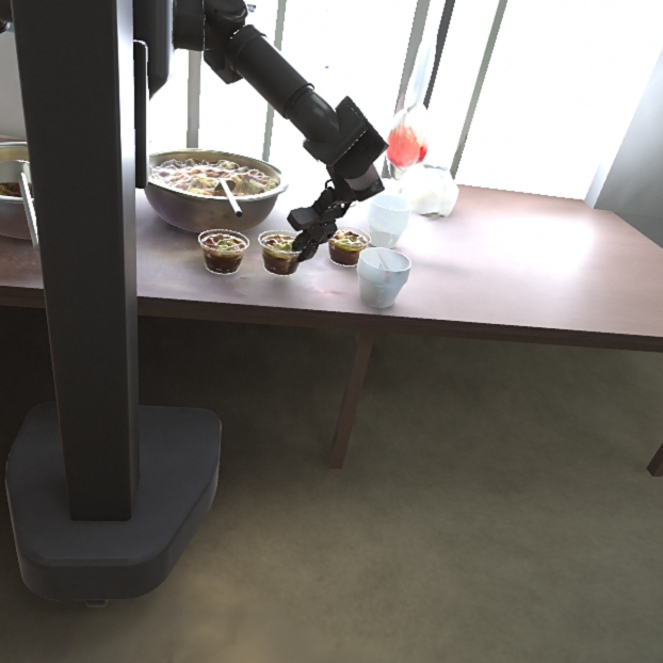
Query: what depth is the spot at pixel (104, 224) at
Tell me briefly.
Result: Depth: 3.4ft.
Query: Which is farther out, the spot at pixel (144, 437) or the white plastic bag at (431, 188)? Tell me briefly.
Result: The white plastic bag at (431, 188), by depth.
Query: Estimate, in the real 3D scene, the distance from the filled clear container at (284, 272) to the spot at pixel (335, 499). Tell me briefly.
Result: I'd say 2.7ft.
Query: How far is the filled clear container at (284, 272) from where the picture was taken? Tell me briefly.
Result: Around 5.4ft.
Query: What distance separates the spot at pixel (5, 563) from the camera? Tell me briefly.
Result: The camera is 5.3ft from the spot at pixel (5, 563).
